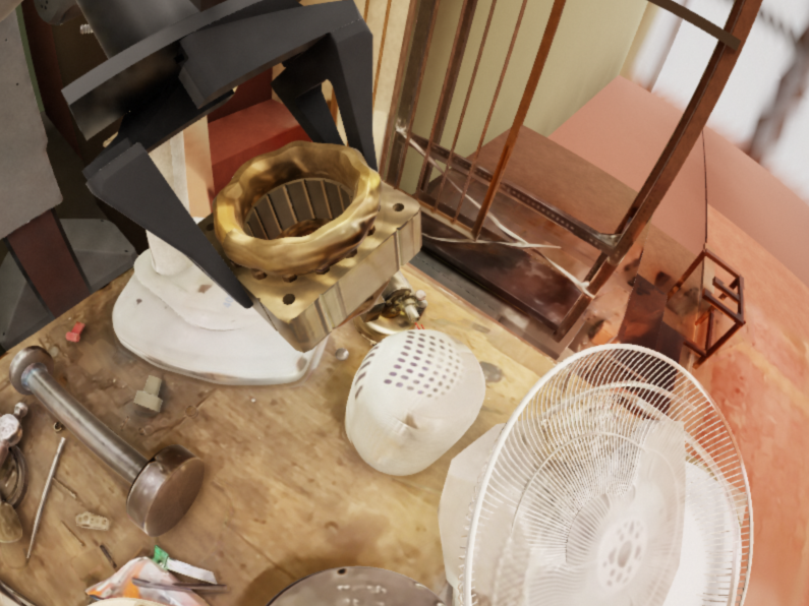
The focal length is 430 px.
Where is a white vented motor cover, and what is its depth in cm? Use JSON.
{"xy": [438, 406], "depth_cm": 30.8}
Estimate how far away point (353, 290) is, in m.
0.16
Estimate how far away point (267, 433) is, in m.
0.41
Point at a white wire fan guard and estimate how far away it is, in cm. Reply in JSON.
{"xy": [598, 523], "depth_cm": 33.4}
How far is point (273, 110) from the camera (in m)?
1.68
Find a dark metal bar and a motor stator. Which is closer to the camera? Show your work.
Dark metal bar: pixel (158, 509), depth ~ 28.2 cm
Motor stator: pixel (305, 243), depth ~ 13.7 cm
Depths: 13.7 < 28.2
Answer: motor stator
